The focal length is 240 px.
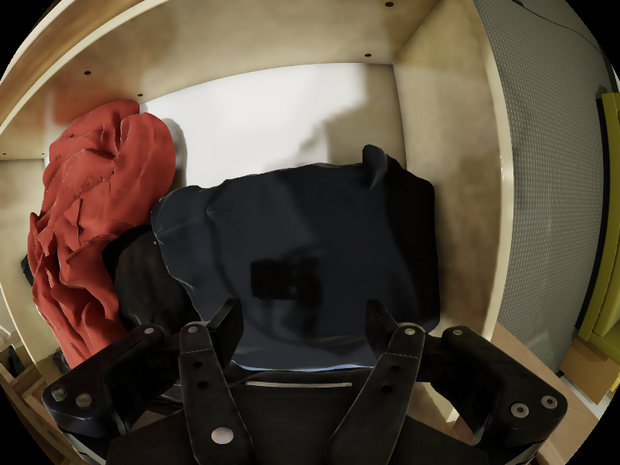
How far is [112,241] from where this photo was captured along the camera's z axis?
182 millimetres

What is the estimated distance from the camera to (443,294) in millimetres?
173

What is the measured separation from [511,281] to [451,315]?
3.859ft

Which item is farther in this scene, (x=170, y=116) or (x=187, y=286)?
(x=170, y=116)

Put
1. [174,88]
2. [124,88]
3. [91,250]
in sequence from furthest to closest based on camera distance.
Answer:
[174,88], [124,88], [91,250]

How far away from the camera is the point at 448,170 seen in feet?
0.498

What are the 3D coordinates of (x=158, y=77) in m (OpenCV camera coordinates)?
(-0.149, -0.153, 0.165)

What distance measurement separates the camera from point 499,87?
86 mm

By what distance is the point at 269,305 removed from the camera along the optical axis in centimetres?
17.7

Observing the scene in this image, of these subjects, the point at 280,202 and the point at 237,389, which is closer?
the point at 237,389

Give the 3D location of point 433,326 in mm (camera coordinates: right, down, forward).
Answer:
(109, 83, 179)

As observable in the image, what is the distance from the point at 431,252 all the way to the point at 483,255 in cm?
5.9

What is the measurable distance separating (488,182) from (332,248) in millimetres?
113

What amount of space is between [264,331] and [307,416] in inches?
5.98

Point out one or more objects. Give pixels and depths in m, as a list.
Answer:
- red cloth (77,288): 0.148 m

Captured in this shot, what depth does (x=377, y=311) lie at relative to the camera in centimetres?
10.5

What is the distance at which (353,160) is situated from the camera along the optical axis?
228 millimetres

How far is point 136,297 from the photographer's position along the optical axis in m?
0.178
